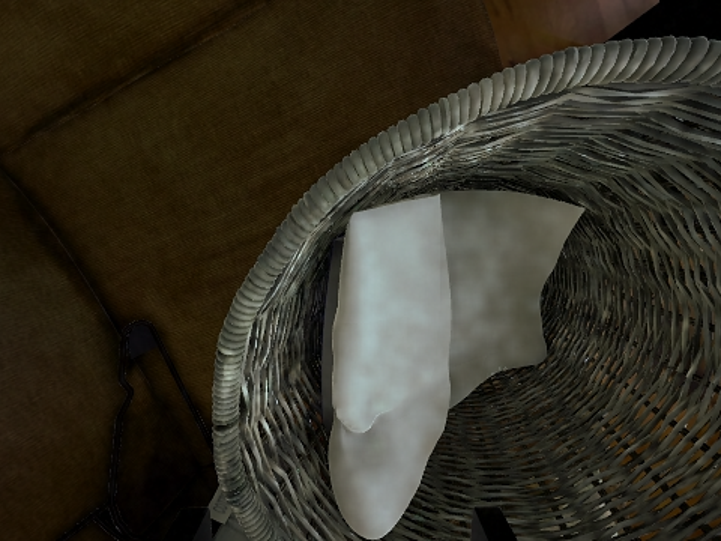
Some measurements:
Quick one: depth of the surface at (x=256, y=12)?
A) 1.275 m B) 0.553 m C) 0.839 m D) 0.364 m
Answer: D
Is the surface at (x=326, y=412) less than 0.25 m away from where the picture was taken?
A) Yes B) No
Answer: A
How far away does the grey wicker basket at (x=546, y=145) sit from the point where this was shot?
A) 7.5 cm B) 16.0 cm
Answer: B
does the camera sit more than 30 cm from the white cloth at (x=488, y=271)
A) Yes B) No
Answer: B
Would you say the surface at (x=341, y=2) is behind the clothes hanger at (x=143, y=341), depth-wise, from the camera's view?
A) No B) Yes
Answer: A
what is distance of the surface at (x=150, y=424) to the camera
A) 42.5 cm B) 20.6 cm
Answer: A
